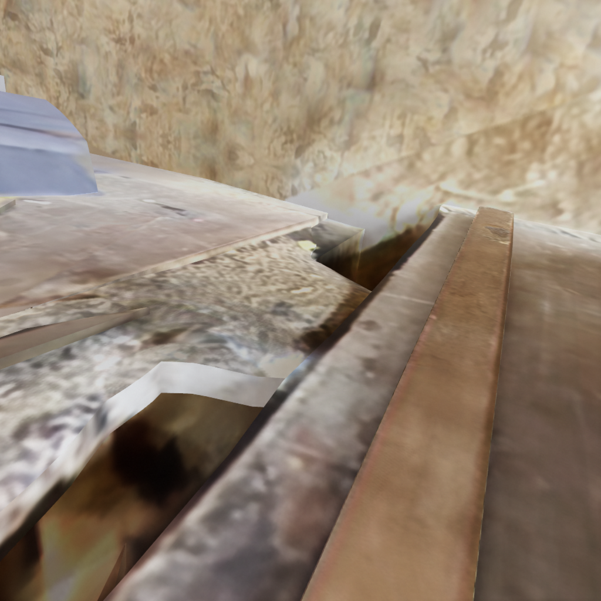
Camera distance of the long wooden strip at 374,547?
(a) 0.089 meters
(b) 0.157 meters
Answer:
(b)
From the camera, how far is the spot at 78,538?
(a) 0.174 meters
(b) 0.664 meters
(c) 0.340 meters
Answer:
(c)
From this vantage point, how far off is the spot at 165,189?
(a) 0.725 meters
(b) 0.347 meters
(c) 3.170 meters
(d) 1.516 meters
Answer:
(a)
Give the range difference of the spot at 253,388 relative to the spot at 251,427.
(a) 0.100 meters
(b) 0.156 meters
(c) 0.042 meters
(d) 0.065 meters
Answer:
(d)
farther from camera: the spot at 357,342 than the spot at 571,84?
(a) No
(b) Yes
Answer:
(a)
